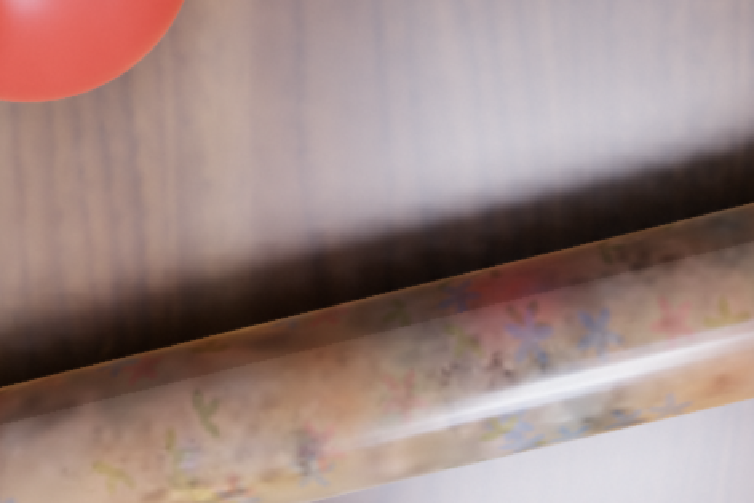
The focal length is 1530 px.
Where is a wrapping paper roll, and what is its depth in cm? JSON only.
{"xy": [492, 382], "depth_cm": 29.3}
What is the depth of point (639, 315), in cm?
29.1
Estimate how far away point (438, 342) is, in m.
0.296
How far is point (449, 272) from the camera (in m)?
0.327
